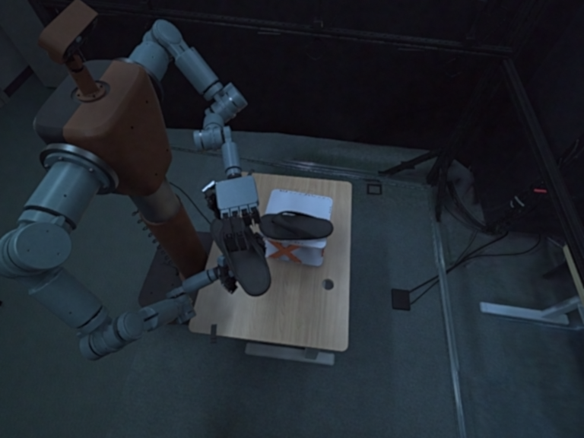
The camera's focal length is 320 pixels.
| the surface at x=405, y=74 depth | 2.02 metres |
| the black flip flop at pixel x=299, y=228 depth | 1.17 metres |
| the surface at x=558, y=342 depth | 1.74 metres |
